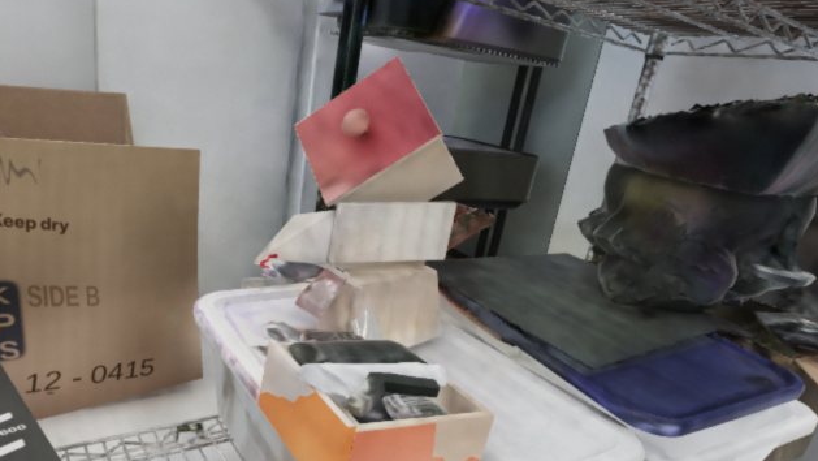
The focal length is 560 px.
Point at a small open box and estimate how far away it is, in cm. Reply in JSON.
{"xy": [394, 436], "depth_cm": 37.0}
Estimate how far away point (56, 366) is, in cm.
89.0
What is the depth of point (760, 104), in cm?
47.0
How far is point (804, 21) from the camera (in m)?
0.678
